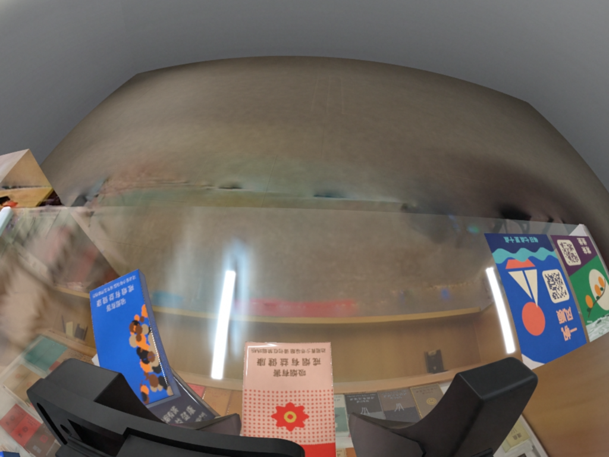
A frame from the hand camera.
Tell me: point (101, 289) or the green qr code sign at (573, 253), which is nearer the camera? Answer: point (101, 289)
whether the blue qr code sign at (548, 307) is farther from the viewer than the blue patterned cigarette pack at (112, 310)
Write 1 for yes and 0 for no. Answer: 1
Who's farther from the camera here, point (144, 365) or point (571, 241)? Answer: point (571, 241)
